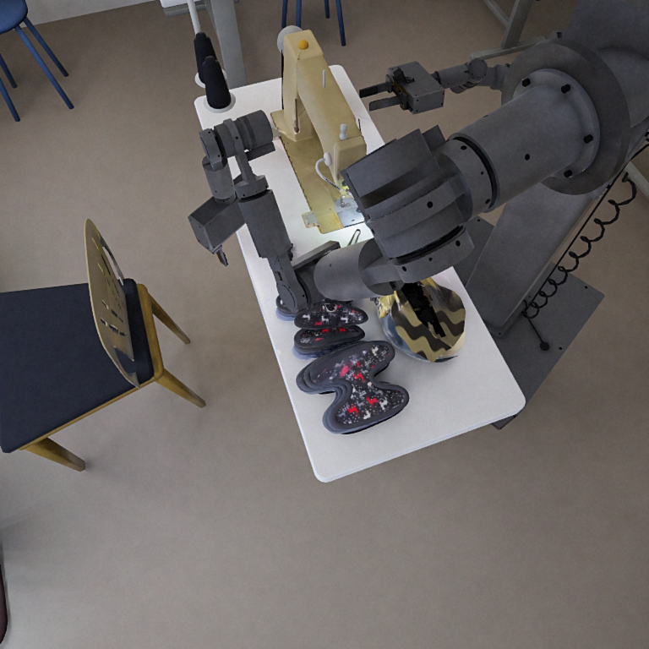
The thread cone located at (213,84) lies at roughly 1.21 m from the camera.
The range from the camera to point (118,444) is 1.74 m.
In the comparison between point (66,418) and point (218,546), the closer to the camera is point (66,418).
Measured from the camera, point (351,238) is 1.24 m away.
The segment joining point (66,418) and the thread cone located at (213,84) has a length of 0.96 m.
The z-distance from the camera to point (520,573) is 1.54 m.
Point (239,517) sits 1.62 m from the camera.
In this image, the depth of point (214,441) is roughly 1.74 m.
